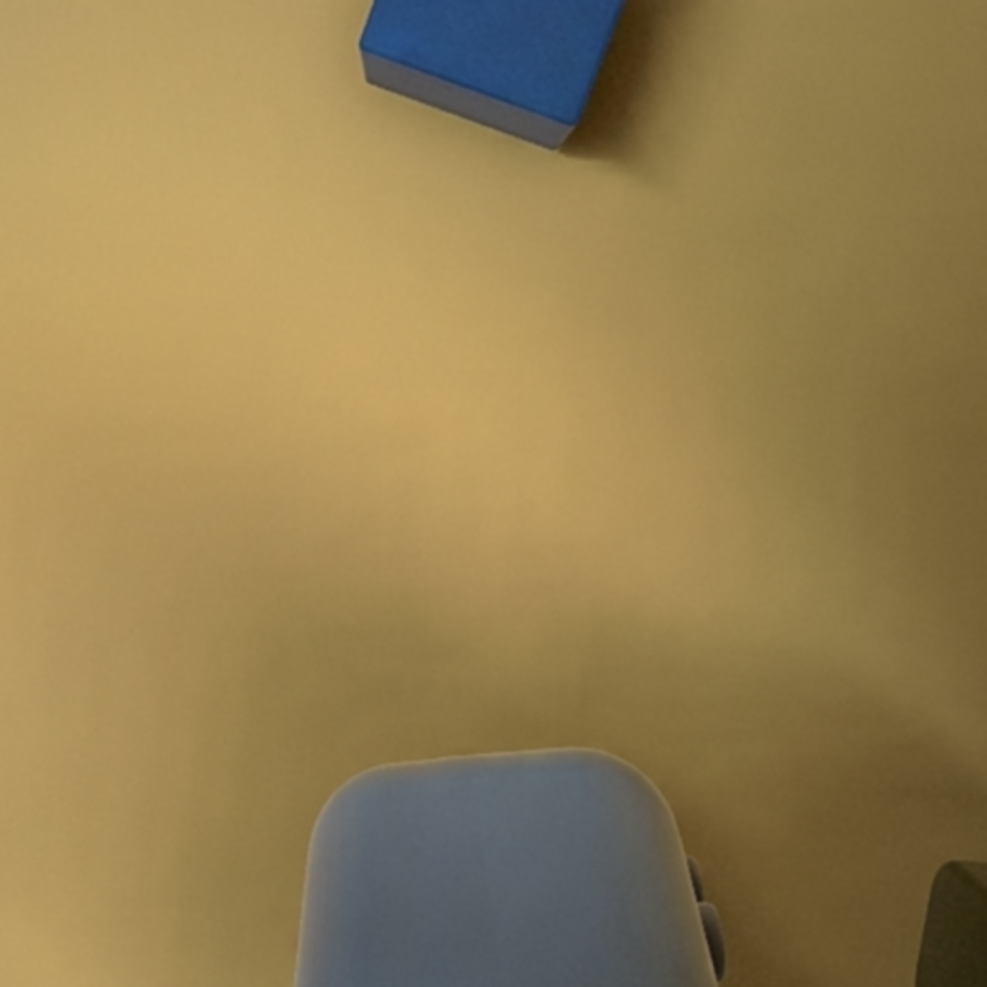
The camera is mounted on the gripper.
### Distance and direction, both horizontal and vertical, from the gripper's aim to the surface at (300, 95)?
left by 1.6 cm and up by 5.0 cm

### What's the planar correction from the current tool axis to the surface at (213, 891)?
left by 2.6 cm and down by 5.1 cm

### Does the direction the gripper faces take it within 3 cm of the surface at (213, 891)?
no

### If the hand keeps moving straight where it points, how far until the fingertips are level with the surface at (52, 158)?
10.8 cm

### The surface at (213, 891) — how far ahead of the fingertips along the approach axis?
9.3 cm

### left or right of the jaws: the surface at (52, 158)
left

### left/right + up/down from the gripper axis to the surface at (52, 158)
left by 4.7 cm and up by 4.2 cm

